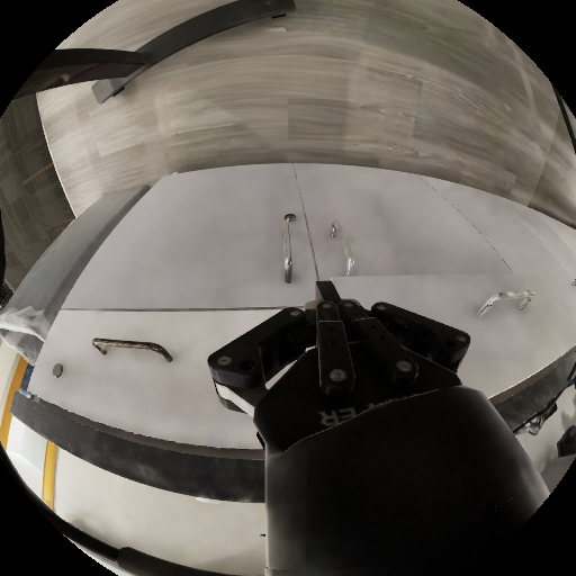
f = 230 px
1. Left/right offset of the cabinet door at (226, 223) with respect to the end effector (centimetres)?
left: 13.1
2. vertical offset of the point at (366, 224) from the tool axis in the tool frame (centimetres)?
up: 1.9
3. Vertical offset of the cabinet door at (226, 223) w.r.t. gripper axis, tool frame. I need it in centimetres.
up: 1.9
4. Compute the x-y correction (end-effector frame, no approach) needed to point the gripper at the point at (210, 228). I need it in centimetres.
left: 15.8, up: 1.3
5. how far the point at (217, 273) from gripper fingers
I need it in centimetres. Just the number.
18.9
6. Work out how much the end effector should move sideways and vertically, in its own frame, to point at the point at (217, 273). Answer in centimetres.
left: 12.0, down: 3.5
